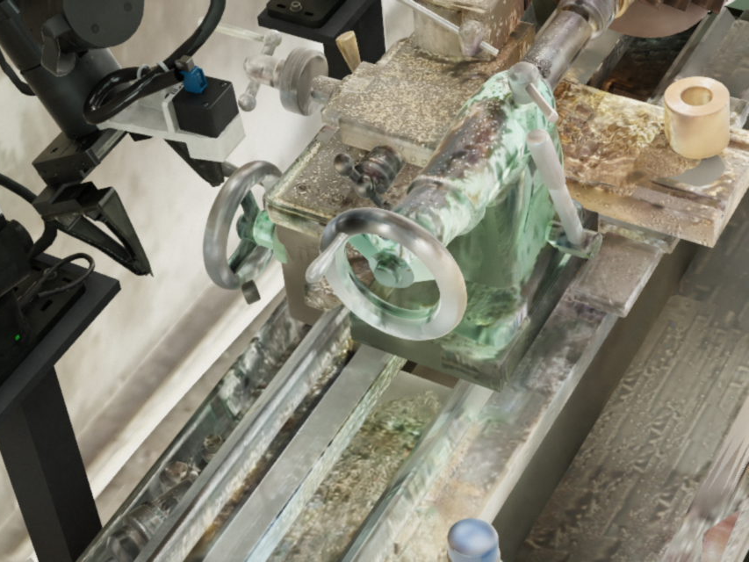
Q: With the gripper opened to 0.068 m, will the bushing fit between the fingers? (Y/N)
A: Y
